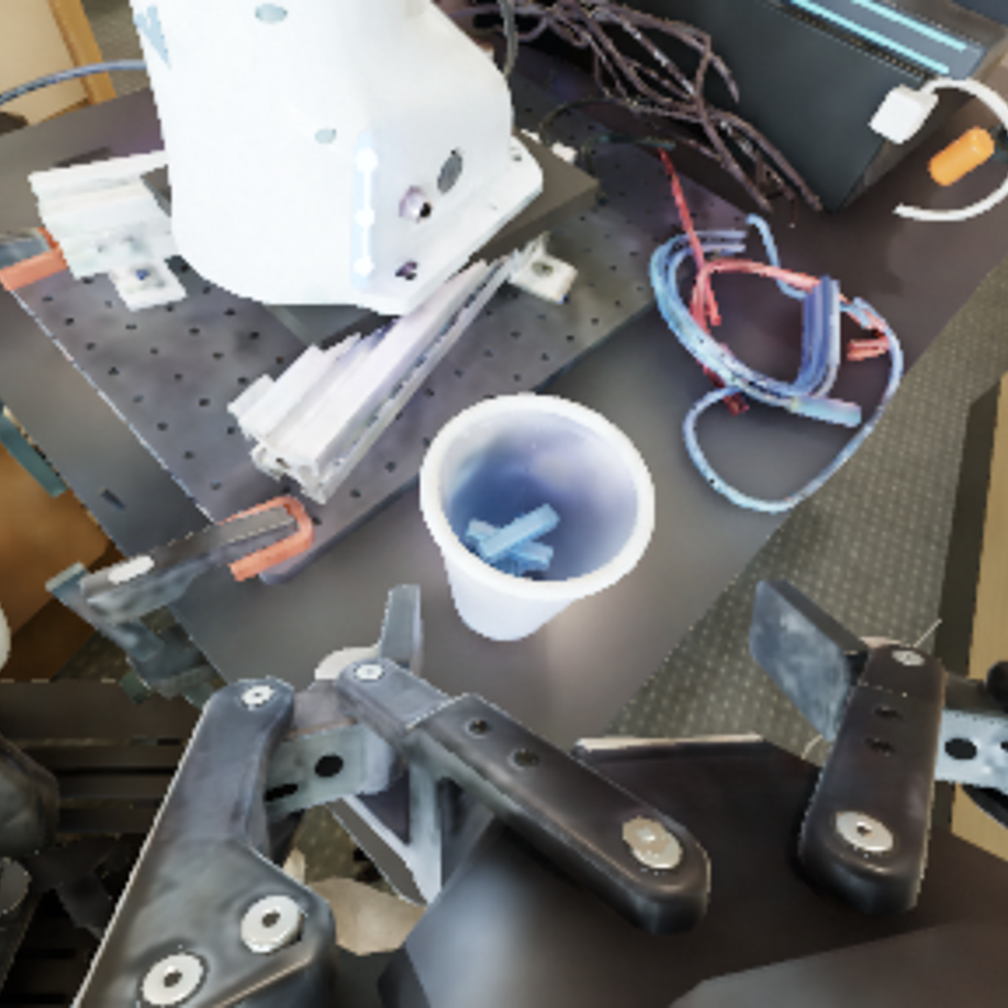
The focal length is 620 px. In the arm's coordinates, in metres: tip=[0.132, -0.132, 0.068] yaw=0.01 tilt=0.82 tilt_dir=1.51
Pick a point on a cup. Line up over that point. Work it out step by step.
Cup: at (467, 477)
Where the gripper would land: (507, 707)
Gap right in the image ~ -0.023 m
Gap up in the image ~ 0.082 m
Image right, in the arm's axes = (cos(yaw), sin(yaw)) = (cos(0.01), sin(0.01)) = (1.000, 0.010)
Image up, in the arm's axes = (-sin(yaw), cos(yaw)) = (-0.010, 1.000)
Move = gap right * image right + gap up * image up = -0.023 * (1.000, 0.010) + 0.082 * (-0.010, 1.000) = (-0.024, 0.082) m
Target = tip + move = (0.132, -0.132) + (-0.024, 0.082) = (0.108, -0.050) m
Distance to move = sqrt((-0.024)**2 + 0.082**2) = 0.085 m
Already lined up (within 0.02 m)? 0.085 >= 0.02, so no
